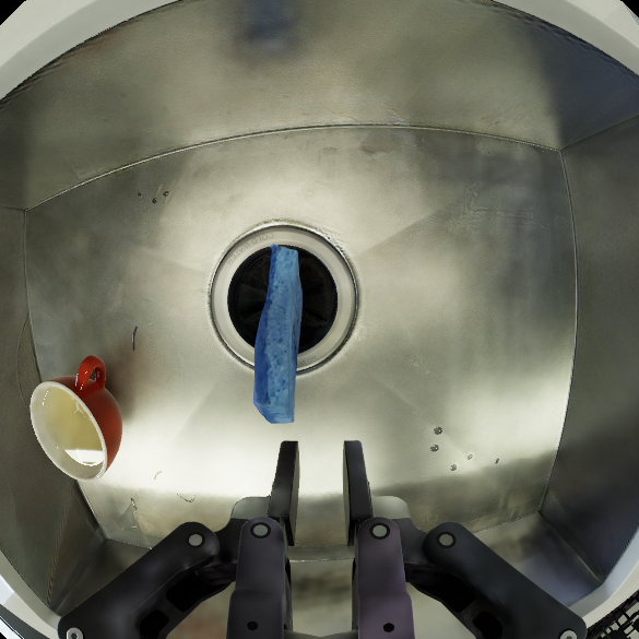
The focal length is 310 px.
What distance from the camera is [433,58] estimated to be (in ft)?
0.382

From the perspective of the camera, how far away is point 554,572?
0.537 feet

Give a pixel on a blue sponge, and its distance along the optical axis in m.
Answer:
(271, 338), 0.167 m

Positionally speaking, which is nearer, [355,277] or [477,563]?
[477,563]

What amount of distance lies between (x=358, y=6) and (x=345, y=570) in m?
0.429

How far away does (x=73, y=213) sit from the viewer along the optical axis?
0.703ft

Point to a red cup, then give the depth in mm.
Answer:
[62, 405], 187 mm

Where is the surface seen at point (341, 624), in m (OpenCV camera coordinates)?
(0.018, 0.272, 0.175)

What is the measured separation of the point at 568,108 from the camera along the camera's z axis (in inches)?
5.18

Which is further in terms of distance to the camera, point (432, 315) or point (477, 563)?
point (432, 315)

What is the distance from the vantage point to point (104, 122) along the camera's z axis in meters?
0.134

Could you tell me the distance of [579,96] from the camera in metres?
0.112

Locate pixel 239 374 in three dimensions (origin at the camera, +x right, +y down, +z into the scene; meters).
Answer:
(-0.066, 0.045, 0.243)

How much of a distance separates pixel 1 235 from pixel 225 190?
9.72 inches

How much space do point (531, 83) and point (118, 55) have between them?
9.10 inches

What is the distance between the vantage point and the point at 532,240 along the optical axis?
22.1cm

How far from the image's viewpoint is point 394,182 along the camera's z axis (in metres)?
0.219

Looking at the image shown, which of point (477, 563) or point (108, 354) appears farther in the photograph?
point (108, 354)

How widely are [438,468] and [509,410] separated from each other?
8.8 cm
